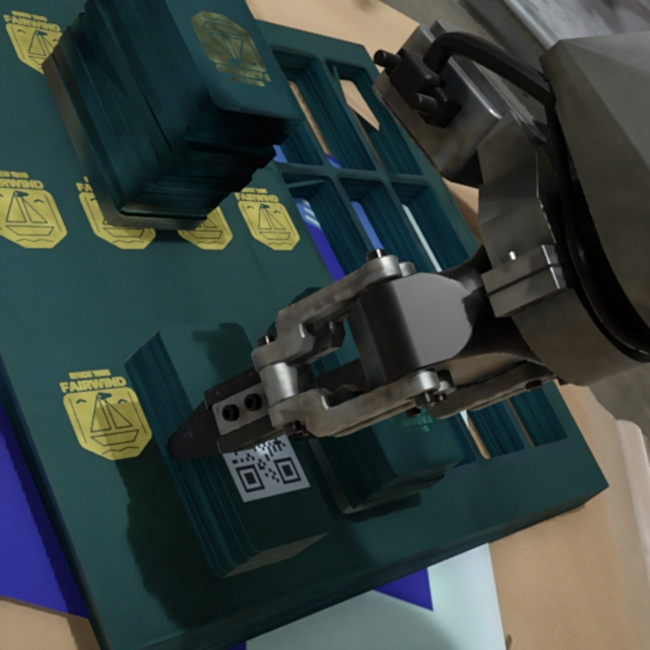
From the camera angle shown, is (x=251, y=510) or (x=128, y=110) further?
(x=128, y=110)

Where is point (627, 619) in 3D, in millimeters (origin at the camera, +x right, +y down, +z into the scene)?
(164, 160, 608)

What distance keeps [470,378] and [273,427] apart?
0.062 m

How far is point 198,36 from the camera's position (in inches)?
17.15

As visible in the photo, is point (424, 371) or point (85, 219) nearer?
point (424, 371)

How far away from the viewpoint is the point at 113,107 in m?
0.461

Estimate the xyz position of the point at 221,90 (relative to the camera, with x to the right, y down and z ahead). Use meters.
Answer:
(-0.039, -0.089, 0.426)

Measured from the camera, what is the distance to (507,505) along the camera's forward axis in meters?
0.548

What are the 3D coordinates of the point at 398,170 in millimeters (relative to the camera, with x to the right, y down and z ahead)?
(45, -95, 690)

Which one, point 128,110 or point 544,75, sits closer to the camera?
point 544,75

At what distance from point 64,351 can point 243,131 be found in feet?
0.363

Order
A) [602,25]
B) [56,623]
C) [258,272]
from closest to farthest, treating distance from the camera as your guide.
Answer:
[56,623] < [258,272] < [602,25]

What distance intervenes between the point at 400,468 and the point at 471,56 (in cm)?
20.3

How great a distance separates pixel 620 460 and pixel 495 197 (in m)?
0.450

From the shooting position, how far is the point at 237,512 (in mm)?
354

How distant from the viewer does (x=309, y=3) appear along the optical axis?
73.7cm

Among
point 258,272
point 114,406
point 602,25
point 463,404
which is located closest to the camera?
point 463,404

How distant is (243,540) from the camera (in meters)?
0.353

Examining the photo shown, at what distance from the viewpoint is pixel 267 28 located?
2.120ft

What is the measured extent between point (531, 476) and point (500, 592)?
0.063 m

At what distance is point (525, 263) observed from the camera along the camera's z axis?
271 millimetres

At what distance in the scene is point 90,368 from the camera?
0.417m

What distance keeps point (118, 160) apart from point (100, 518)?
0.154m
